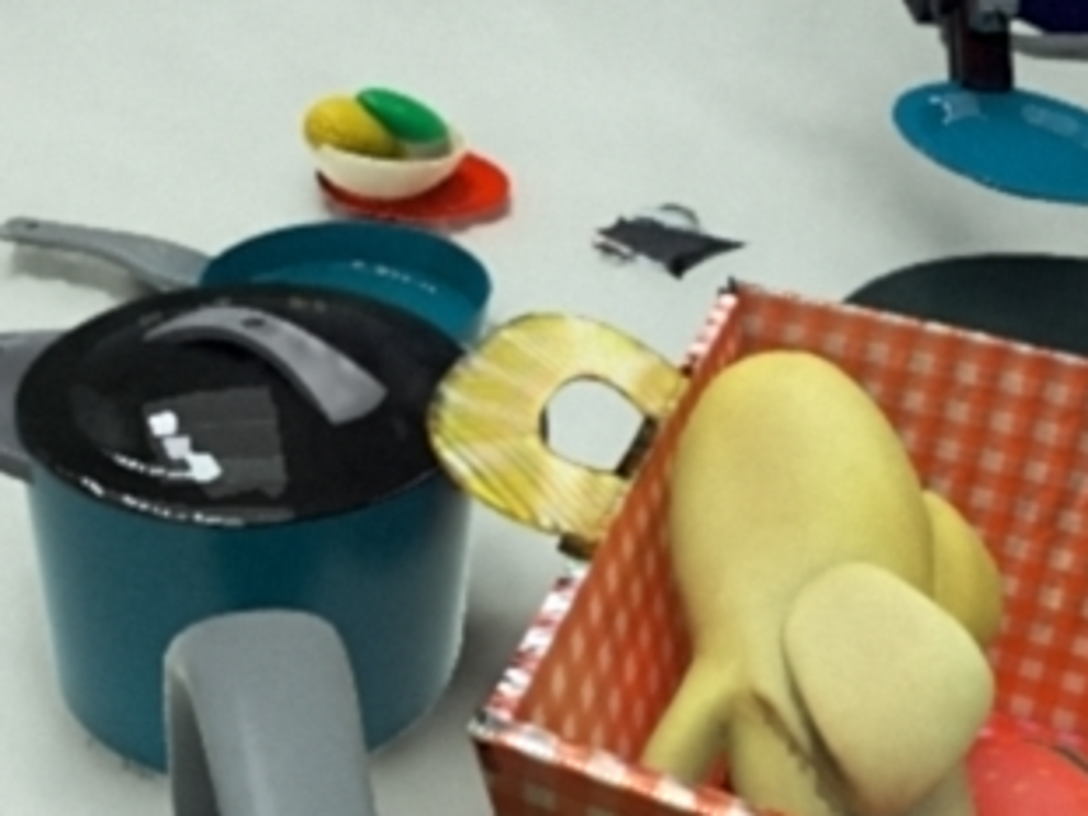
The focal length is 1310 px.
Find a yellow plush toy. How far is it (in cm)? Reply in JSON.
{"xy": [823, 572], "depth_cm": 24.2}
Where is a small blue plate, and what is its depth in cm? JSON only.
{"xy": [991, 141], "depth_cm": 50.9}
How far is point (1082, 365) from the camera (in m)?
0.33
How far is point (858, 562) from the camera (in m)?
0.25
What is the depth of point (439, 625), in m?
0.32
